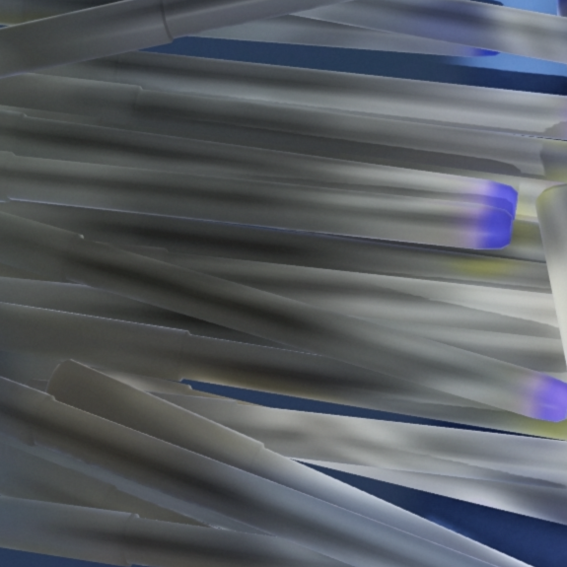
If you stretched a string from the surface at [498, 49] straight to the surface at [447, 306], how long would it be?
0.052 m.

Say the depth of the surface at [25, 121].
0.413 m.

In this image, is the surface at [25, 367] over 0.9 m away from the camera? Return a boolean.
False

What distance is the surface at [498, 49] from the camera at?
0.401 m.

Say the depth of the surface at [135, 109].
0.421 m.

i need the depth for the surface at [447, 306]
0.395 m.

